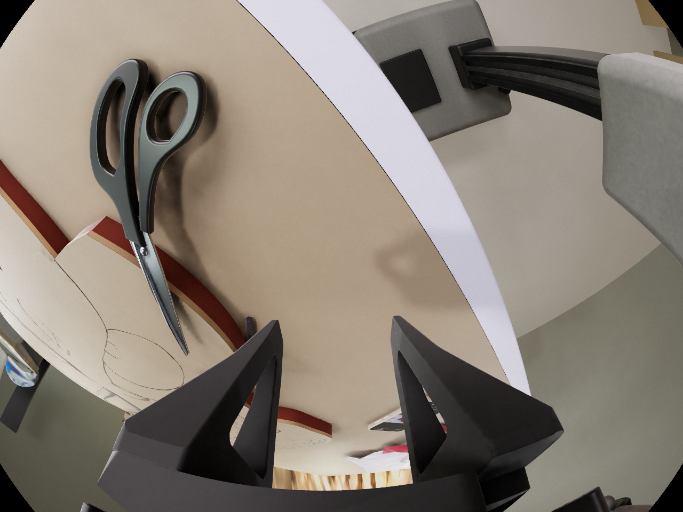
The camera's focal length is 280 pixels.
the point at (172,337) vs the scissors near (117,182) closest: The scissors near (117,182)
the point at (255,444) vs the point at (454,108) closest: The point at (255,444)
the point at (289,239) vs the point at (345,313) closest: The point at (289,239)
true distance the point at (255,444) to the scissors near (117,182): 17 cm
